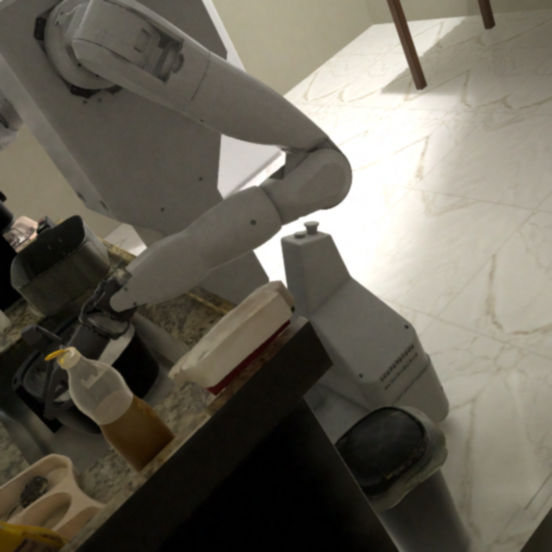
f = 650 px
the white folded cloth near (222,337) or the dark grey container near (62,253) nearer to camera
Reply in plain English. -> Of the white folded cloth near (222,337) and the dark grey container near (62,253), the camera is closer to the white folded cloth.
i need the depth for pixel (322,158)
Reply in plain English. -> The camera is separated from pixel (322,158) by 116.9 cm.
Which is nearer to the camera, would you say: pixel (363,378) or pixel (153,435)? Reply in plain English. -> Between pixel (363,378) and pixel (153,435), the one closer to the camera is pixel (153,435).
Estimate how far from the lens pixel (313,193) is. Reply in plain English. -> The estimated depth of pixel (313,193) from the camera is 116.5 cm.
From this vantage point, how far off is pixel (258,504)? Reply in plain English. -> The camera's distance to pixel (258,504) comes out to 95.7 cm.
Which sits in front relative to the camera, pixel (375,505) or pixel (103,303)? Reply in plain English. -> Weighing pixel (375,505) against pixel (103,303) for camera distance, the nearer is pixel (103,303).
